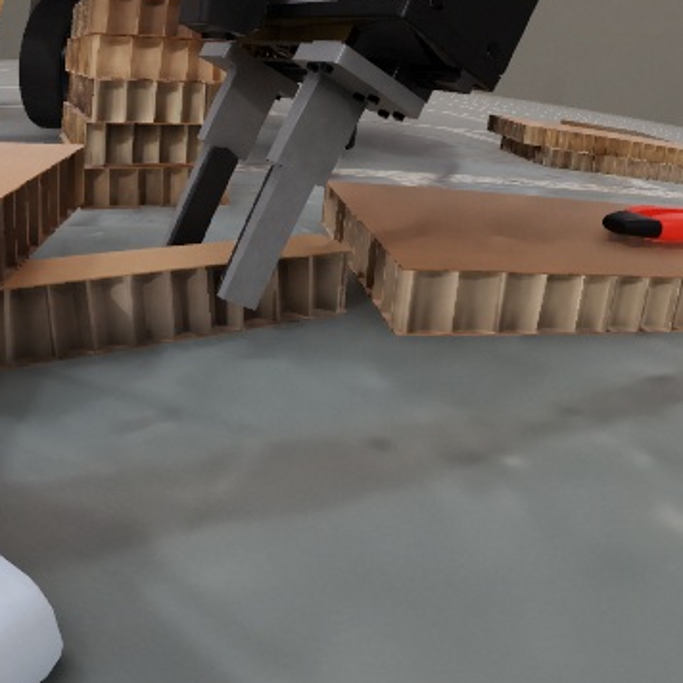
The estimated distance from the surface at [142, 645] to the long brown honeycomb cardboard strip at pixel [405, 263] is 17.2 cm.
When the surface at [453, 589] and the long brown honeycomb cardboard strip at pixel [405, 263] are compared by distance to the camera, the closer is the surface at [453, 589].
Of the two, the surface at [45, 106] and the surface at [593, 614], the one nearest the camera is the surface at [593, 614].
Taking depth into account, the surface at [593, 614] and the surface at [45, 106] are 70.2 cm apart.
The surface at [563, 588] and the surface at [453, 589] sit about 2.3 cm from each other.
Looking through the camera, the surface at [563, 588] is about 13.0 cm away.
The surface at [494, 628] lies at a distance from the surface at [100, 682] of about 7.1 cm.
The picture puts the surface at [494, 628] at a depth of 12.0 cm.
